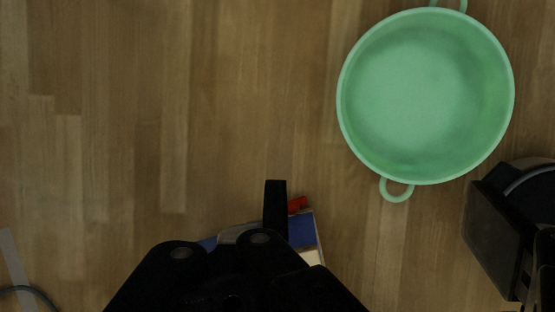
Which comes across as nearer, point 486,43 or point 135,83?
point 486,43

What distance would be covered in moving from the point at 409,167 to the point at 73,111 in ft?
1.111

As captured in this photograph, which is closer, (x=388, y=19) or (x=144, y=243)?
(x=388, y=19)

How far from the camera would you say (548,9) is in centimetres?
46.1

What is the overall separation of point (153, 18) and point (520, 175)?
1.218 feet

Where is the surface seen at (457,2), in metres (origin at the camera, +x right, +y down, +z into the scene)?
(0.171, -0.146, 0.462)

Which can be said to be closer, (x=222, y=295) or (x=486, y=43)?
(x=222, y=295)

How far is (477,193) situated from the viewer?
0.506 feet

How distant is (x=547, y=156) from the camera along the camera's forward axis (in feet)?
1.589

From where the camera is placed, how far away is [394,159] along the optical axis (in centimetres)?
48.0

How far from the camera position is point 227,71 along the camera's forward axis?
18.88 inches

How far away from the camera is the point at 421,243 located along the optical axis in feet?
1.652

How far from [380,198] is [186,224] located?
202 millimetres

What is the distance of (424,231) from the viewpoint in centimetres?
50.1

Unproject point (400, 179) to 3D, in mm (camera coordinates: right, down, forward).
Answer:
(110, 21, 436)

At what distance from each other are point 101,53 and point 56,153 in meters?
0.114

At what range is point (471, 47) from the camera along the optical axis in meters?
0.449
